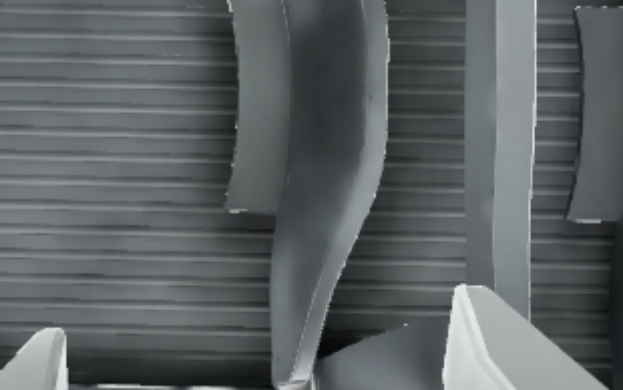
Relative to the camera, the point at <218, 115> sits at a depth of 23.7 cm.
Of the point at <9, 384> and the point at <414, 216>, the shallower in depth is the point at <9, 384>.
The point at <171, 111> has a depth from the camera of 23.6 cm.
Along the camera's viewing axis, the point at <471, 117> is 17.9 cm out.
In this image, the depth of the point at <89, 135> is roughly 23.4 cm.
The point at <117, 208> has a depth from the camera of 23.4 cm.
